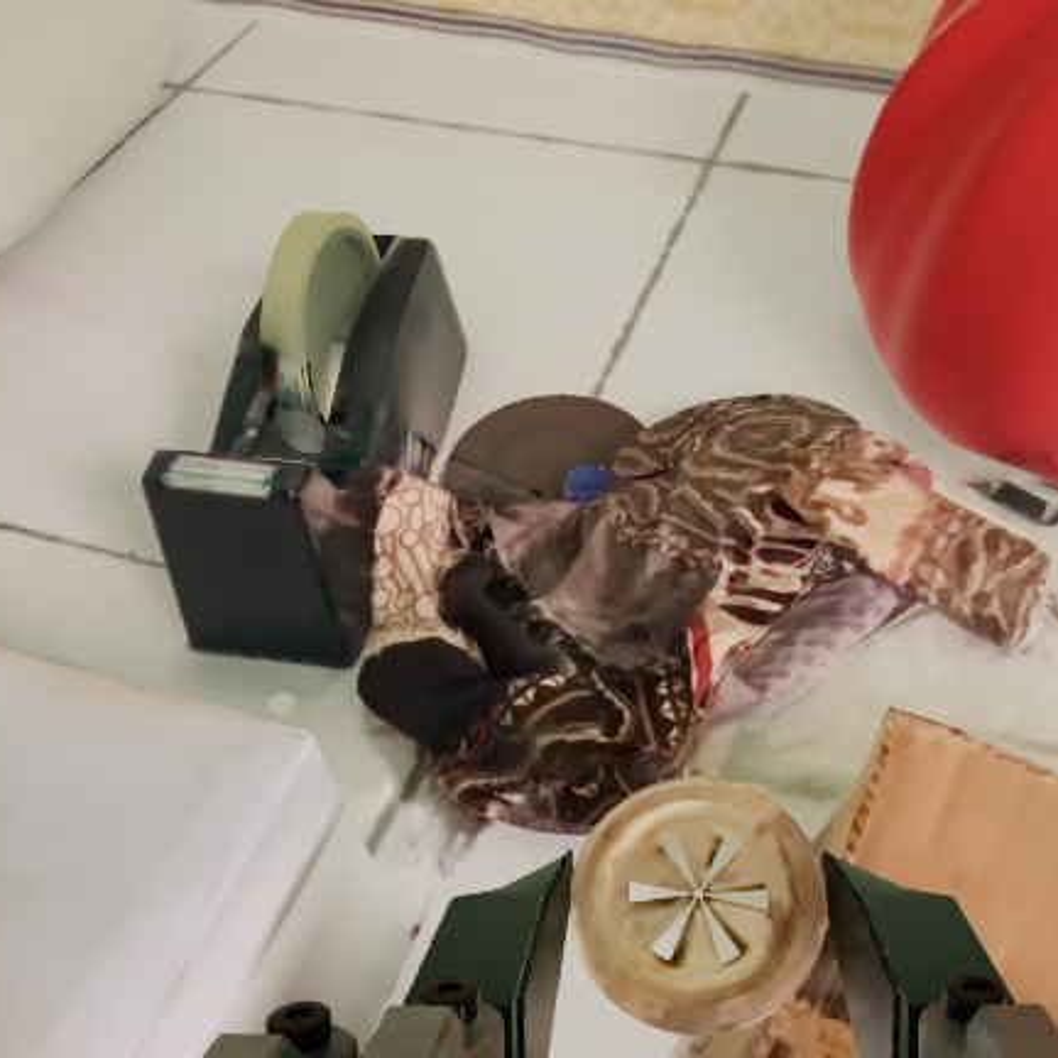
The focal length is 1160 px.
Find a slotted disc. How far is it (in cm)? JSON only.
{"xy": [716, 1002], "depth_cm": 15.9}
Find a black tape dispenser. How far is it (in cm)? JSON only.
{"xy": [285, 530], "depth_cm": 35.3}
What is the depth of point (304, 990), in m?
0.26
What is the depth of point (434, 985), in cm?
10.8
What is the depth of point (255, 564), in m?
0.36
